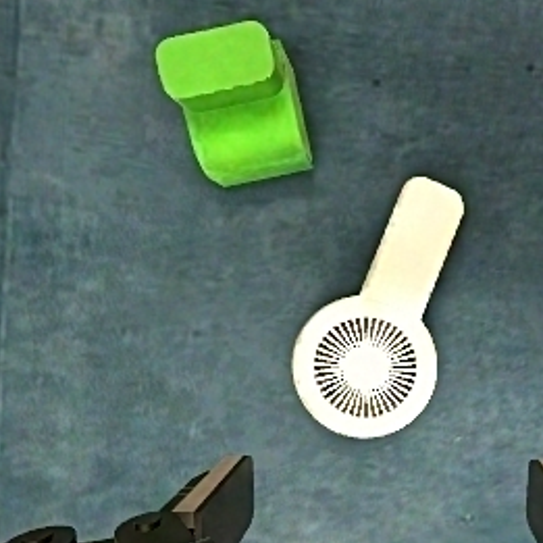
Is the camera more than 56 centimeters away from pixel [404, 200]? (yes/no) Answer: no
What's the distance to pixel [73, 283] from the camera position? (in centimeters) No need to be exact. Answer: 36 centimeters
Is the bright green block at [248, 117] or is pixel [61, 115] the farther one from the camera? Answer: pixel [61, 115]
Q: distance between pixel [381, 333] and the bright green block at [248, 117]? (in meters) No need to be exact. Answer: 0.15 meters
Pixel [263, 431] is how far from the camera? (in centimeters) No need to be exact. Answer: 32 centimeters
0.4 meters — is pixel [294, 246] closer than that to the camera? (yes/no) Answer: yes
